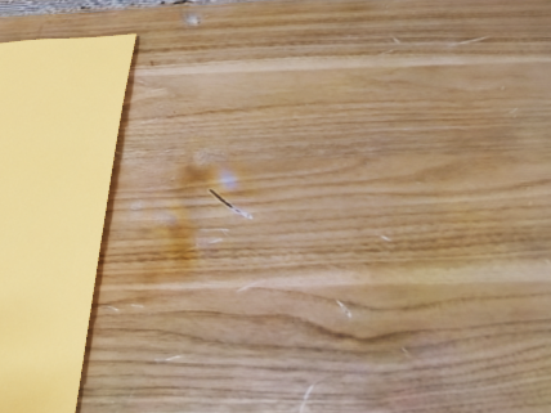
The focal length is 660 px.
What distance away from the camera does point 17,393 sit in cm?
40.6

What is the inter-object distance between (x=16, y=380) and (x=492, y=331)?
28.2 centimetres

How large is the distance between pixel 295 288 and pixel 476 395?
4.88 inches

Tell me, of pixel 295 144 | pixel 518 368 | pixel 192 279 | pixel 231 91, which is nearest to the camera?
pixel 518 368

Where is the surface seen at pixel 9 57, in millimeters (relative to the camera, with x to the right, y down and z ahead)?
(-209, -119, 538)

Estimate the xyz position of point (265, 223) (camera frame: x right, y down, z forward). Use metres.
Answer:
(-0.006, 0.011, 0.438)

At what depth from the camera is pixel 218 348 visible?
403 millimetres

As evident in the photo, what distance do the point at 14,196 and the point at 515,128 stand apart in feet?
1.153

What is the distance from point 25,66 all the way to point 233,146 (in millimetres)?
188

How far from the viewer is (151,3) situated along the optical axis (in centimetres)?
55.1

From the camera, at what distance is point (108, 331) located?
1.373 feet

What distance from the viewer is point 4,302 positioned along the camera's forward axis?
43.5 centimetres

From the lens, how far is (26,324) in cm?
42.6

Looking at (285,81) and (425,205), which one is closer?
(425,205)

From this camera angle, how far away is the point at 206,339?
1.334 feet

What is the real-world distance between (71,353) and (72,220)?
9.1 cm

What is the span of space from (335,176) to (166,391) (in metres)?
0.172

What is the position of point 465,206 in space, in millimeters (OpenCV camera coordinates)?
(125, 0, 423)

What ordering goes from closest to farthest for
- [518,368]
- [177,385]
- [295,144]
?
1. [518,368]
2. [177,385]
3. [295,144]

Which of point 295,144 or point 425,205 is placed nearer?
point 425,205

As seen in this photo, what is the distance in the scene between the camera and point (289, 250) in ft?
1.399

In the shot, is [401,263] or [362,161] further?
[362,161]

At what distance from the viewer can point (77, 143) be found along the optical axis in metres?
0.488
